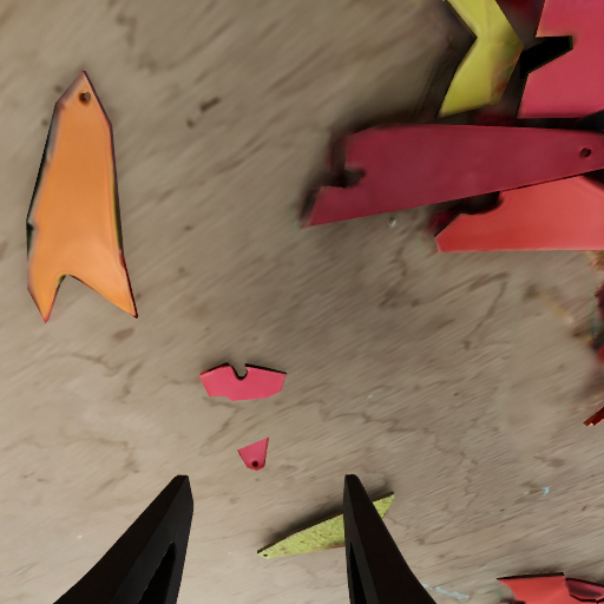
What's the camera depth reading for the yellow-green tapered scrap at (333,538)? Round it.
0.19 meters
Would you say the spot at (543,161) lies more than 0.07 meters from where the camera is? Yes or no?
yes
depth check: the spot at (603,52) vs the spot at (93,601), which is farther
the spot at (603,52)
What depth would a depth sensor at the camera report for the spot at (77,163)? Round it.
0.11 meters
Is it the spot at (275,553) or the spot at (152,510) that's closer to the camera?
the spot at (152,510)
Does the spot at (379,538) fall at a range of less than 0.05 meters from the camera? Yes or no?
no
